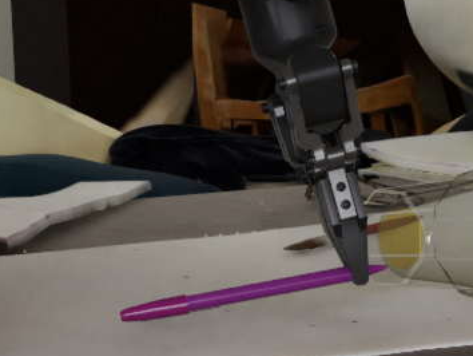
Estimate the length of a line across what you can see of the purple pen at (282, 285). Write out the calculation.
True span ≈ 9.1 cm
Opposite edges: (187, 304), (351, 273)
Apparent span = √((351 - 187)² + (304 - 273)²) = 167 px
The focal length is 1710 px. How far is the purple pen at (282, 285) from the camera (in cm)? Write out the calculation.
Depth = focal length × true span / apparent span = 1710 × 9.1 / 167 = 93.2 cm
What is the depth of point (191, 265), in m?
1.187
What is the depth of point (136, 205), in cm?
161.1
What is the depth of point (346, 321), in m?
0.971
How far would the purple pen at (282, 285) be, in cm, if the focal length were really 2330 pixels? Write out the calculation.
Depth = focal length × true span / apparent span = 2330 × 9.1 / 167 = 127.0 cm
